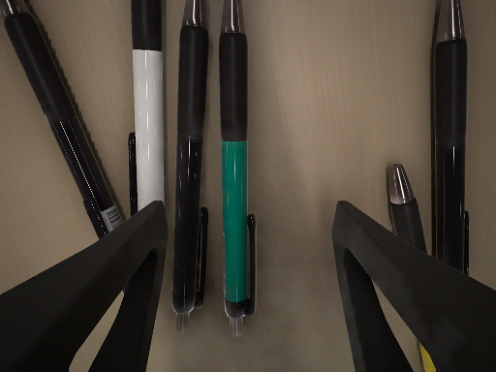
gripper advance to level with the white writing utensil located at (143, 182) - 1 in
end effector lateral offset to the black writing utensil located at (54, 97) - Left 3 in
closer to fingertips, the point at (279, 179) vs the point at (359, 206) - The point at (279, 179)
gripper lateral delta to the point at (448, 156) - Right 3 in
